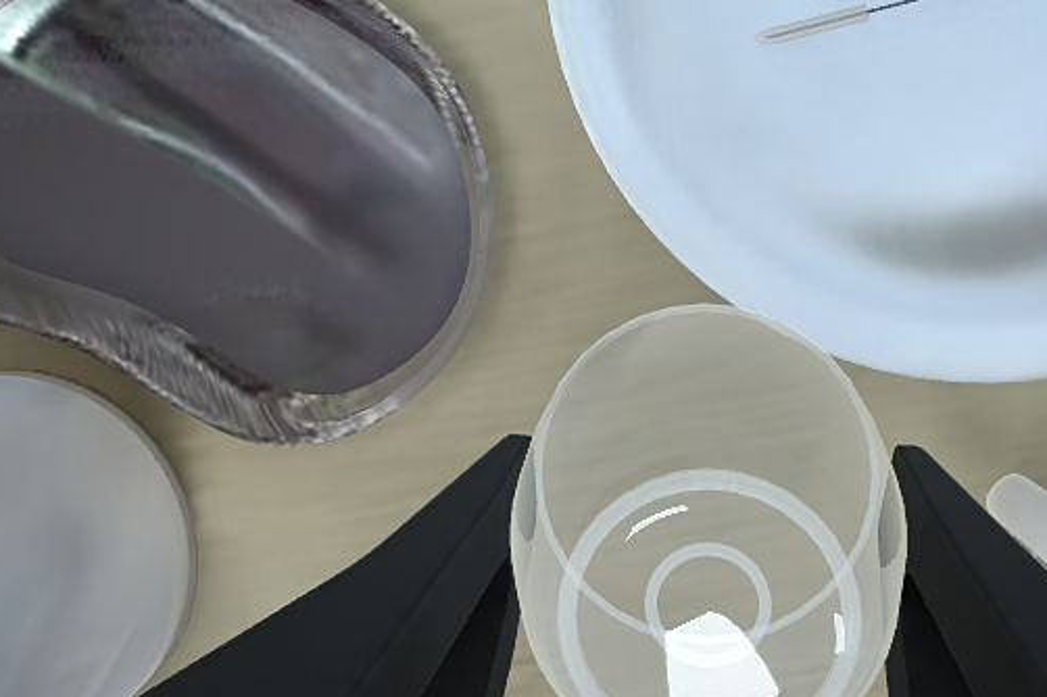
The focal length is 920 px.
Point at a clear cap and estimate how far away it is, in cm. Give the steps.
Pixel: (722, 572)
Edge pixels: (511, 537), (907, 537)
Size in the image = 907 - 511 = 396 px
Physical size ≈ 3.7 cm
Depth = focal length × physical size / size in the image = 920 × 3.7 / 396 = 8.6 cm
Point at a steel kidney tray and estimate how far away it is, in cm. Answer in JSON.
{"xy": [242, 255], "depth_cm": 27.5}
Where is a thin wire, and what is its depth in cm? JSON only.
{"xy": [783, 34], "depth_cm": 25.4}
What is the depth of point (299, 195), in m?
0.273
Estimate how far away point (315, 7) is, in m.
0.269
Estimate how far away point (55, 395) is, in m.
0.269
